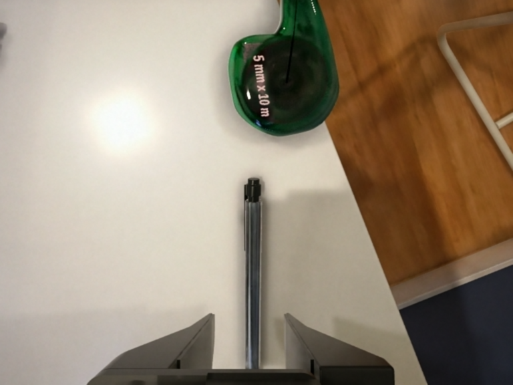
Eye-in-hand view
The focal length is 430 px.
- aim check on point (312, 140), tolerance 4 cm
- no
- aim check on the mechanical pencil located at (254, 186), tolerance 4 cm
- no
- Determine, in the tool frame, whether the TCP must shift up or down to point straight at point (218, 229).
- up
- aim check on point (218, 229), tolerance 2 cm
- no
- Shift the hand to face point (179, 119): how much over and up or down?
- 3.7 cm to the left, 10.1 cm up
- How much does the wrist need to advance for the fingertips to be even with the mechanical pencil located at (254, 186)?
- 2.3 cm
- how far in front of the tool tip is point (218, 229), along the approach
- 4.0 cm
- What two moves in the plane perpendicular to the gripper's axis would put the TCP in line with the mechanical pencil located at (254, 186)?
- 0.2 cm to the right, 6.7 cm up
